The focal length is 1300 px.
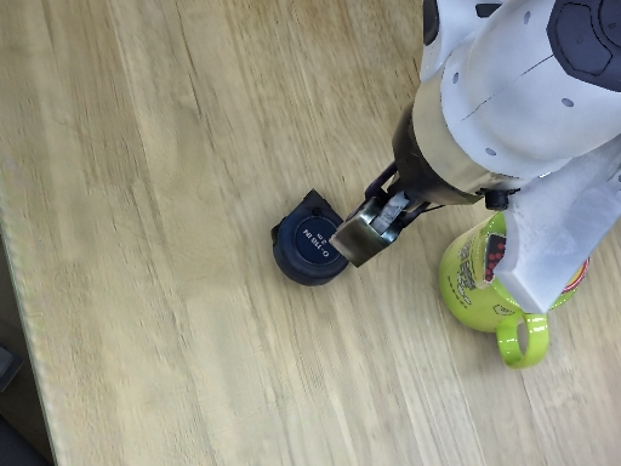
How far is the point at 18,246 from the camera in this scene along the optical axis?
3.228 feet

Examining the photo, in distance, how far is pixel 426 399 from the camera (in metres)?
1.031

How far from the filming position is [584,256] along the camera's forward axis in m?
0.760

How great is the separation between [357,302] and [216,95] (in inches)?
7.96

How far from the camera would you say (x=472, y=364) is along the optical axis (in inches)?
41.23

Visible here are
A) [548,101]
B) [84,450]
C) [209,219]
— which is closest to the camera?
[548,101]

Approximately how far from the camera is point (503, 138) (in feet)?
2.160

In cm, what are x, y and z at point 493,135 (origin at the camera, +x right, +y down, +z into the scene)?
(9.4, -5.0, 67.0)

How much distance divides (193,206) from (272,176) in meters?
0.070

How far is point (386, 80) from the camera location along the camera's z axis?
3.568 feet

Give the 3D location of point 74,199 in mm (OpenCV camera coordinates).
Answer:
(-182, -26, 1002)

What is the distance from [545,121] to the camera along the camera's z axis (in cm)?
62.2

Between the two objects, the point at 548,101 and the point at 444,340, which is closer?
the point at 548,101

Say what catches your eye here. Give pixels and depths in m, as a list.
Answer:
- dark blue tape measure (302, 262): 0.996 m

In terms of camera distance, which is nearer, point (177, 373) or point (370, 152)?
point (177, 373)

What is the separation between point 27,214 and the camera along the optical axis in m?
0.991

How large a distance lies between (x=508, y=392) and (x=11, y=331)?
0.796 meters

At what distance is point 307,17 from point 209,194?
0.177 m
